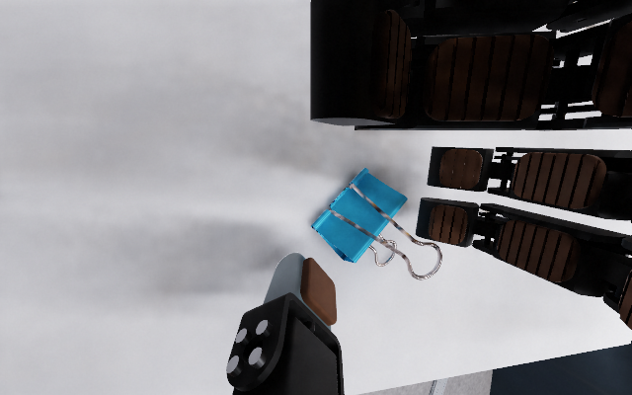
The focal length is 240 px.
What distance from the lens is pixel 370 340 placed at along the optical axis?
148 mm

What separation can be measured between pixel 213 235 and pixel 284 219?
0.032 meters

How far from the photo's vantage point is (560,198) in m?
0.083

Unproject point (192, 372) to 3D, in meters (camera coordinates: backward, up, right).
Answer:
(-0.106, -0.076, -0.054)

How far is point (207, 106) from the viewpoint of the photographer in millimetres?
98

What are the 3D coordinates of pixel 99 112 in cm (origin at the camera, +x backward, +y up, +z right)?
(-8.4, 2.9, -7.5)

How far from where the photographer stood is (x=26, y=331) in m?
0.083

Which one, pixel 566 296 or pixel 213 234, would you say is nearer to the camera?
pixel 213 234

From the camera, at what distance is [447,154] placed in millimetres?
113

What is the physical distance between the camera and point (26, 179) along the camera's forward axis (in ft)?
0.258

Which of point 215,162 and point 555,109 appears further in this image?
point 215,162

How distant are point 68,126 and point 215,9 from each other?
6.8 cm

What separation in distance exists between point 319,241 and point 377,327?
71 millimetres

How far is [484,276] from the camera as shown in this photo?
0.623 ft

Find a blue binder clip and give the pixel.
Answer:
[357,229]

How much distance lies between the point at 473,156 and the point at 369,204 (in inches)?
1.95

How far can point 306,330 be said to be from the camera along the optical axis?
2.73 inches
